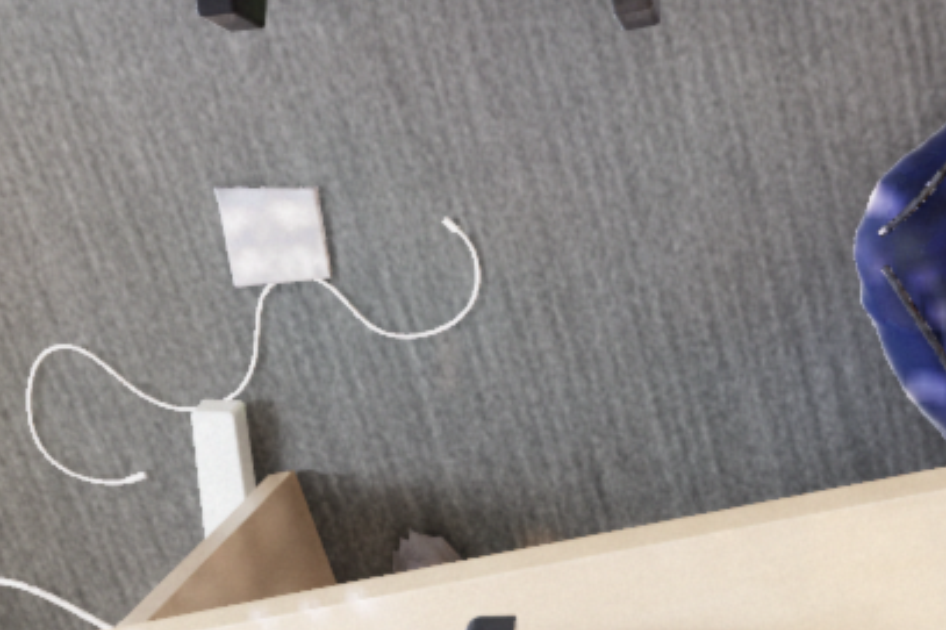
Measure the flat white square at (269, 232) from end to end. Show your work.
Real size ≈ 11.0 cm
Endpoints: (225, 238), (322, 226)
Size in pixels = √((322 − 225)² + (238 − 226)²) = 98 px
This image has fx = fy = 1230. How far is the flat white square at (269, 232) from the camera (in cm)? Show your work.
Depth = focal length × real size ÷ size in pixels = 1230 × 11.0 ÷ 98 = 138.1 cm
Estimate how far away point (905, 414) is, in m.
1.329
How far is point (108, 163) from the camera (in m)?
1.308
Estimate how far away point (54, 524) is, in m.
1.468
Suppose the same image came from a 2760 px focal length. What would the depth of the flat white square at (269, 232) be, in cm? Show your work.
Depth = focal length × real size ÷ size in pixels = 2760 × 11.0 ÷ 98 = 309.8 cm
